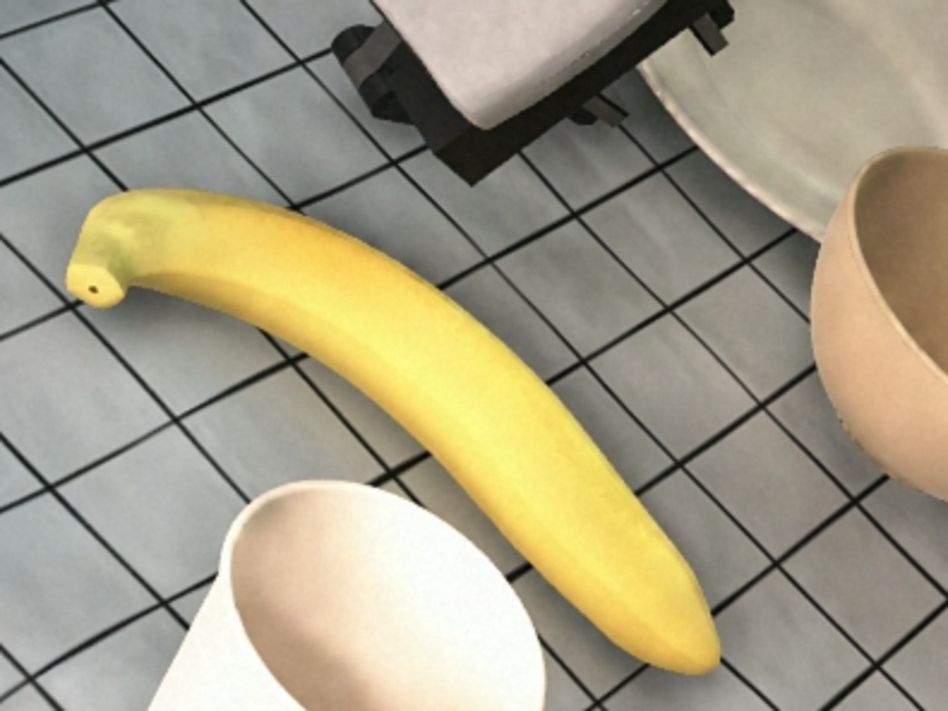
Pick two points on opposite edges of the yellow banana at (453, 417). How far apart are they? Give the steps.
Physical span ≈ 17.1 cm
Opposite edges: (109, 197), (693, 572)
Span in the image = √((693 - 109)² + (572 - 197)²) = 694 px
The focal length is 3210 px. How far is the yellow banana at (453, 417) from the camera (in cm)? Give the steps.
Depth = focal length · physical span / span in the image = 3210 · 17.1 / 694 = 79.1 cm
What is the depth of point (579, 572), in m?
0.802
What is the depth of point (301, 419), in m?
0.803
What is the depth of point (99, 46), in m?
0.853
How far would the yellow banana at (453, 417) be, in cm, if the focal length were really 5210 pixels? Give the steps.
Depth = focal length · physical span / span in the image = 5210 · 17.1 / 694 = 128.4 cm
